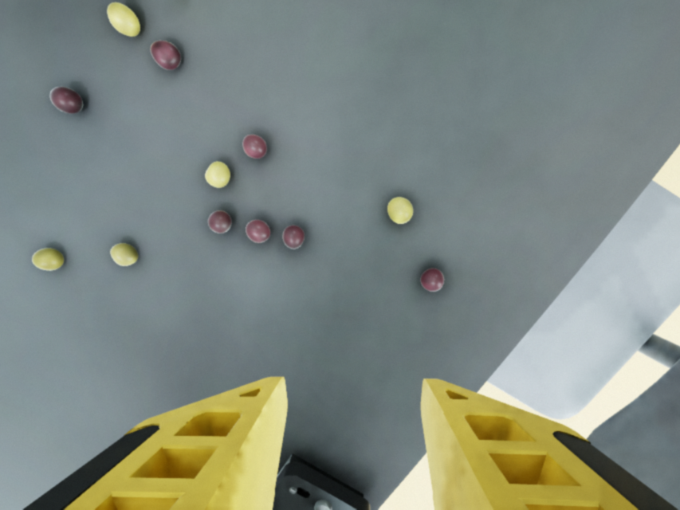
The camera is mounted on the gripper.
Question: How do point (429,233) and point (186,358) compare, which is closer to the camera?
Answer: point (429,233)

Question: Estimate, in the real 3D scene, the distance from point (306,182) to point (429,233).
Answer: 8.3 cm

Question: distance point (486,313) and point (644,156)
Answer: 12.4 cm

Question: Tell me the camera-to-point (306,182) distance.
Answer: 17.3 cm

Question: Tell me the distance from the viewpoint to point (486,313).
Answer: 17.7 cm

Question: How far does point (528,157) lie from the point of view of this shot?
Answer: 15.9 cm

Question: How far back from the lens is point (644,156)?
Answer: 15.3 cm

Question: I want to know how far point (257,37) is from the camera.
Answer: 16.1 cm

